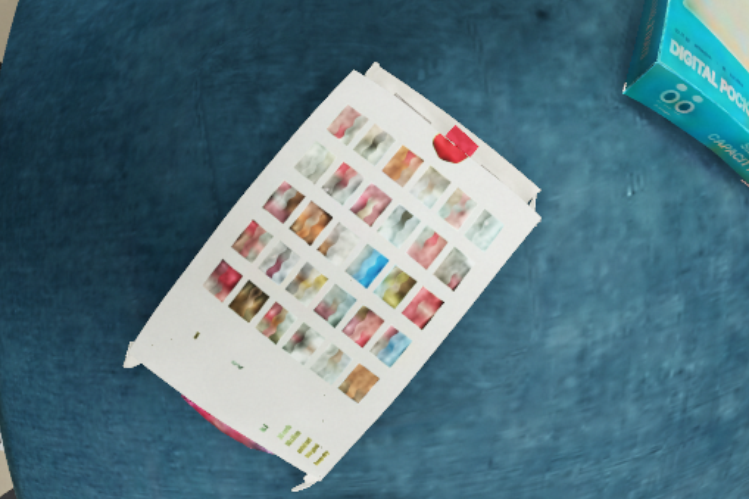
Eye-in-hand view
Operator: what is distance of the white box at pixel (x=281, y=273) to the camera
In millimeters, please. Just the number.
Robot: 163
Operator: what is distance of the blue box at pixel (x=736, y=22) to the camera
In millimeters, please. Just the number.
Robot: 154
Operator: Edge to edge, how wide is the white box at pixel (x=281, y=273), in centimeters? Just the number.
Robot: 9.4
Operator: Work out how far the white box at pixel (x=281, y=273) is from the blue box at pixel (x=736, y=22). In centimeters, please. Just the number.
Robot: 26.5
